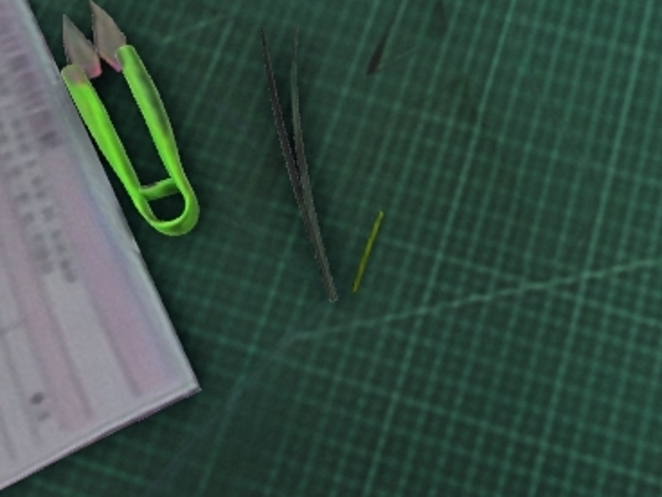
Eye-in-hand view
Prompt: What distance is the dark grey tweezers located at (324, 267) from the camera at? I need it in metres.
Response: 0.164

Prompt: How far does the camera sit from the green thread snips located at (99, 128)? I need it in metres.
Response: 0.179

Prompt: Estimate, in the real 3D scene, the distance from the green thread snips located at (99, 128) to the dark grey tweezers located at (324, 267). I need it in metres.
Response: 0.091

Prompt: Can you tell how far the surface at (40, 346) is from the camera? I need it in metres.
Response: 0.162

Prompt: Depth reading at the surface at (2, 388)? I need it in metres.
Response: 0.159

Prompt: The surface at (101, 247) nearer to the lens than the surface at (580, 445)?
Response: no

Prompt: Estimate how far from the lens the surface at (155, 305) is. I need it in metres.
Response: 0.164

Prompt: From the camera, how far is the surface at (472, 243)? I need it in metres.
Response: 0.172

